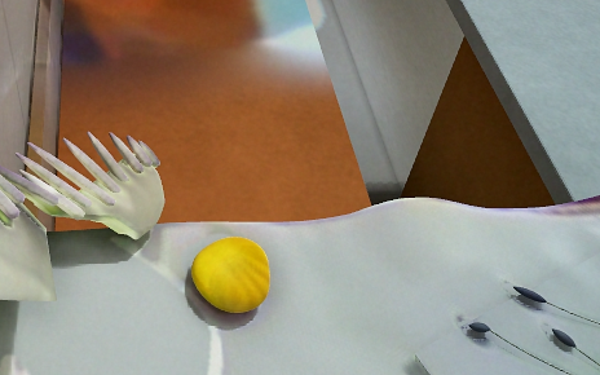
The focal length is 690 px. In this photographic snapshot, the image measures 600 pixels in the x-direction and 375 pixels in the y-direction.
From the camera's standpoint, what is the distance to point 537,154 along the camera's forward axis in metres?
0.558

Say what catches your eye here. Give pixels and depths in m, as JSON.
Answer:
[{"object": "yellow blob", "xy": [245, 277], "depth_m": 0.225}]

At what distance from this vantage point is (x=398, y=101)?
1181 mm

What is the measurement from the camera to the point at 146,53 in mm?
891

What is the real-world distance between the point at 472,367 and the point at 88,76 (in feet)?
2.348

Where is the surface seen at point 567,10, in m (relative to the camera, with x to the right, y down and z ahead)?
(0.275, -0.182, 0.700)

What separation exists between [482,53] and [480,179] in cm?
15.0

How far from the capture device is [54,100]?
789mm

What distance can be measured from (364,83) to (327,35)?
0.138 m

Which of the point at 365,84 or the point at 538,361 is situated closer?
the point at 538,361

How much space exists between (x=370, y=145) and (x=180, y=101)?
0.361 metres

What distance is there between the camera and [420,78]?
1.235m

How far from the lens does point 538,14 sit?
686 mm

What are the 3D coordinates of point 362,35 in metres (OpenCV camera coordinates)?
(0.118, -0.284, 1.293)

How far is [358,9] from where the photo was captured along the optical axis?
1.349m

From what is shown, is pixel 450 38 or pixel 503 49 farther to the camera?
pixel 450 38

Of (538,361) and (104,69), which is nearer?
(538,361)

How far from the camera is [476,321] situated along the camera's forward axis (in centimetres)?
24.1
